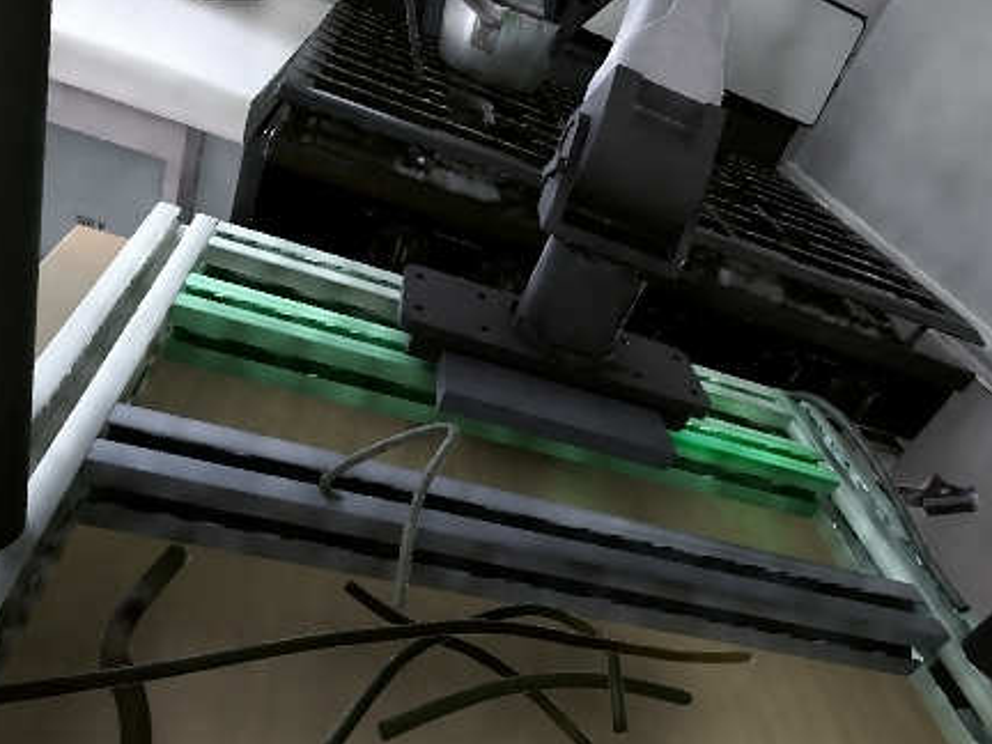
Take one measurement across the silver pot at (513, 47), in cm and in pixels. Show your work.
True span ≈ 13.6 cm
Edges: (443, 12), (551, 64)
Span in the image = √((551 − 443)² + (64 − 12)²) = 120 px
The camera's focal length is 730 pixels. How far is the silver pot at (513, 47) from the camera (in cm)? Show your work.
Depth = focal length × true span / span in the image = 730 × 13.6 / 120 = 82.7 cm
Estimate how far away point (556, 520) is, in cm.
35.3
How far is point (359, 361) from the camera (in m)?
0.410
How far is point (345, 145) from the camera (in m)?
0.629
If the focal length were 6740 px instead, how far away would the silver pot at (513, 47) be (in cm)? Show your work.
Depth = focal length × true span / span in the image = 6740 × 13.6 / 120 = 763.9 cm
